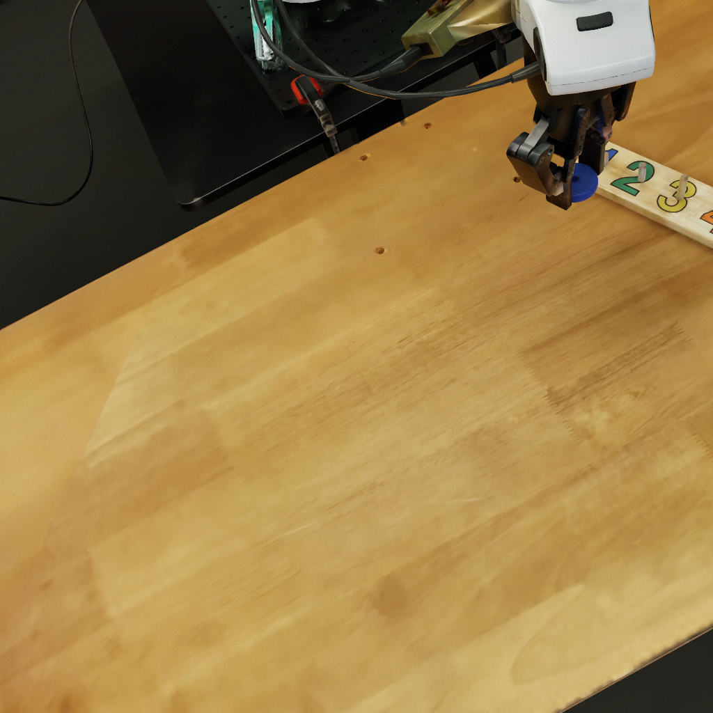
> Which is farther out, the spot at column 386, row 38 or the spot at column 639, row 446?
The spot at column 386, row 38 is deeper.
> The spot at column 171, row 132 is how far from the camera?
That's 96.5 cm.
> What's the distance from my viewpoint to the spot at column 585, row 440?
Depth: 65.8 cm.
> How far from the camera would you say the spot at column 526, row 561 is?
62.1 cm from the camera.
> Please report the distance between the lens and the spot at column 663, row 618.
About 57.9 cm from the camera.
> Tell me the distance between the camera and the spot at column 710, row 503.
Roughly 61.1 cm from the viewpoint.
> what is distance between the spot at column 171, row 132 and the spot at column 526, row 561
My estimate is 66.2 cm.
